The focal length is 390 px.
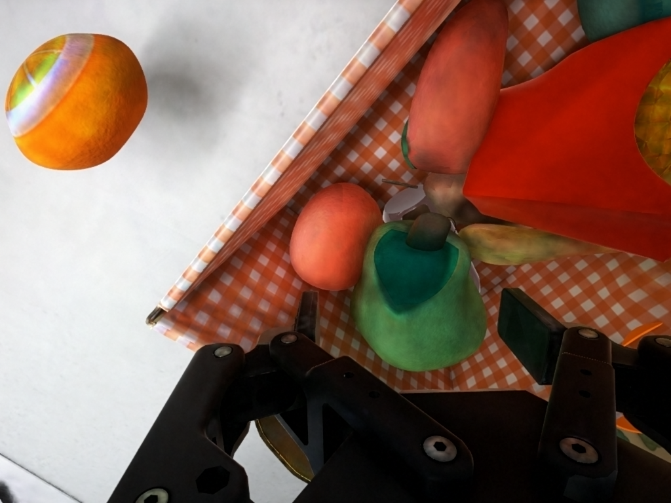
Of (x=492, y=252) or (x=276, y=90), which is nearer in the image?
(x=492, y=252)

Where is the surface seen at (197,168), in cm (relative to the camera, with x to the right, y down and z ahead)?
(-7.7, -4.6, 22.0)

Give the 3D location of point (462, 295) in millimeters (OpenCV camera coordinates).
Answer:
(55, 19, 169)

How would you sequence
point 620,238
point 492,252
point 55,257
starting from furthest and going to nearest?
1. point 55,257
2. point 492,252
3. point 620,238

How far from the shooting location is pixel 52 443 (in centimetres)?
34.8

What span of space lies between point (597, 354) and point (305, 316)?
0.087 metres

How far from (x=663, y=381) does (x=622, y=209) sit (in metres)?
0.049

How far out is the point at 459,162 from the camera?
161mm

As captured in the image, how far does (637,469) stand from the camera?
7.4cm

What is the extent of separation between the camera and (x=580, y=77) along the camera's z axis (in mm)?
142

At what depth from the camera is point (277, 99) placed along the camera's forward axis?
0.200 metres

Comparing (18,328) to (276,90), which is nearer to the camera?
(276,90)

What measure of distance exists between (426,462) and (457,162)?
0.123m

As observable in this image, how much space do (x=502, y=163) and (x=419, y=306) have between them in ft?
0.208

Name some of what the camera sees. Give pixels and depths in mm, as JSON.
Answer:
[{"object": "red toy french fries", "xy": [533, 173], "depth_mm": 137}, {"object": "reddish-orange elongated toy food", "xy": [452, 120], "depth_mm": 149}, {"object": "orange-red round toy food", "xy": [316, 231], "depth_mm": 181}, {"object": "green toy fruit", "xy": [441, 321], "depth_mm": 167}, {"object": "orange toy fruit", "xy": [65, 83], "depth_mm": 128}]

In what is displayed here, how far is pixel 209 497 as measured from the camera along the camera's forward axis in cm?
6.7

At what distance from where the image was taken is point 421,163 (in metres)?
0.171

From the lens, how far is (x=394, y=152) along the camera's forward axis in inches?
8.19
